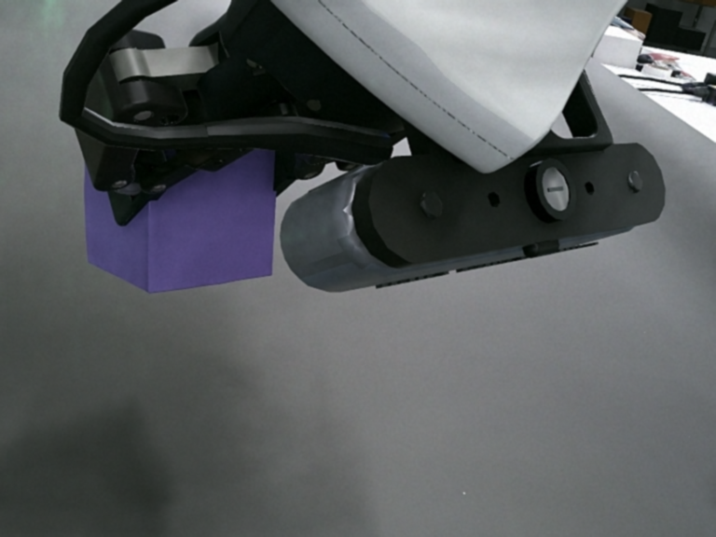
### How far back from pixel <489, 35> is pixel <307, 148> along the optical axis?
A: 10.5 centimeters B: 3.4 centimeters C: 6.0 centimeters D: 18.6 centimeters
B

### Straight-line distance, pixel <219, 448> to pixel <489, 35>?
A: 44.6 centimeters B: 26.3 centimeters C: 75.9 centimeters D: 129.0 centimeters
B

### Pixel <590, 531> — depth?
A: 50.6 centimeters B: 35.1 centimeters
B

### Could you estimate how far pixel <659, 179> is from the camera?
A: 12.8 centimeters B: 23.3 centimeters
B

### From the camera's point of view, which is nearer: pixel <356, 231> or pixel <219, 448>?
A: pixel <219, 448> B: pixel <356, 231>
B

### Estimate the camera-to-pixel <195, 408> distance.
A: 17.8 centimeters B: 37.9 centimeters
B

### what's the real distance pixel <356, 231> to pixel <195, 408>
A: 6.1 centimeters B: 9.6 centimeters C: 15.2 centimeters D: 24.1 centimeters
D

